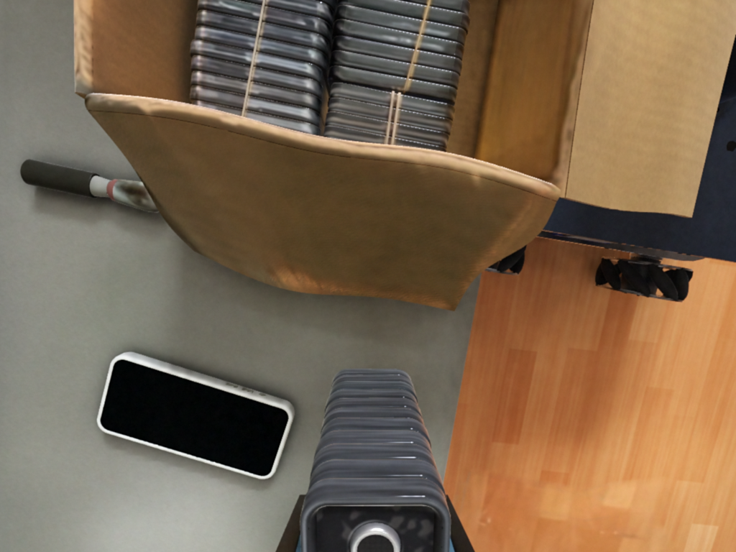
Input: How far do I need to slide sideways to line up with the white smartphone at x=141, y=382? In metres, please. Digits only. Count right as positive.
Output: -0.206
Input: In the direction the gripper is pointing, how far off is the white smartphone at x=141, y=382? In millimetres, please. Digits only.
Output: 145
